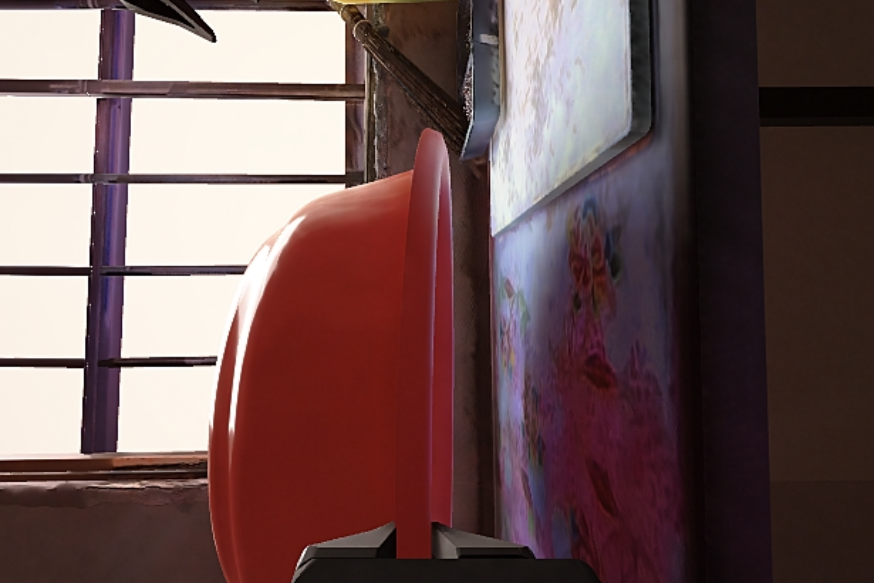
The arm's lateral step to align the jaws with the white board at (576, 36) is 10.0 cm to the right.
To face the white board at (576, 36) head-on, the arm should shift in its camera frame up.
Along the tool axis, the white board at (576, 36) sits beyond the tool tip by 11.9 cm.
